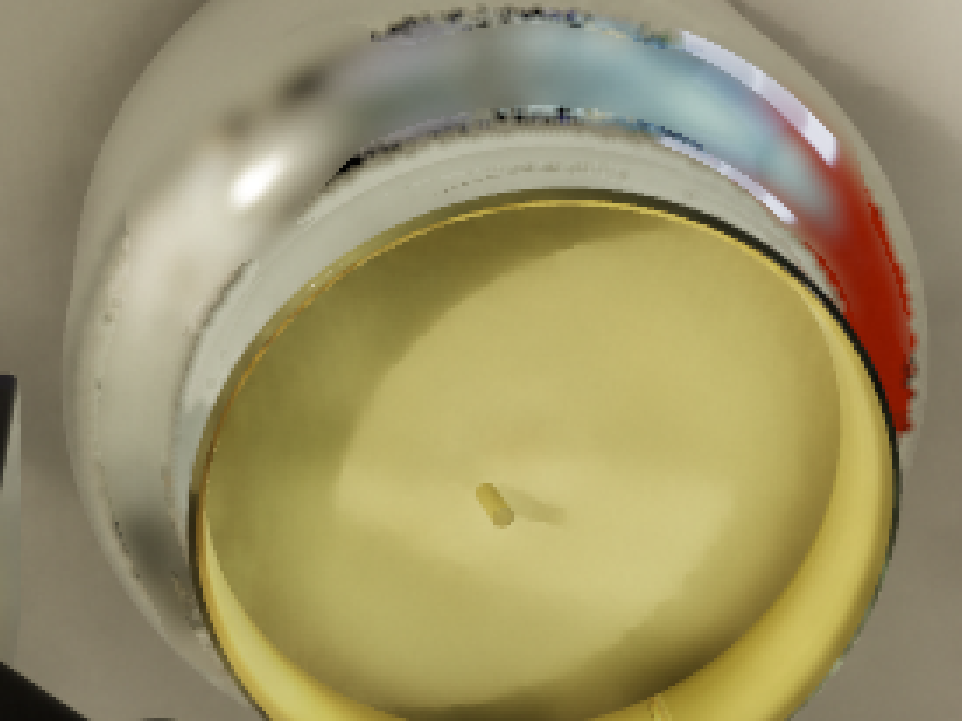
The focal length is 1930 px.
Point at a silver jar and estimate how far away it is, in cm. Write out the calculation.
Position in the image: (397, 267)
Opposite edges: (139, 80), (853, 647)
Span in the image = √((853 - 139)² + (647 - 80)²) = 912 px
Actual span ≈ 8.2 cm
Distance from the camera = focal length × actual span / span in the image = 1930 × 8.2 / 912 = 17.4 cm
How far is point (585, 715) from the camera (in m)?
0.18
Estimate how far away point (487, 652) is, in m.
0.18
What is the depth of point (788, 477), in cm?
17.2
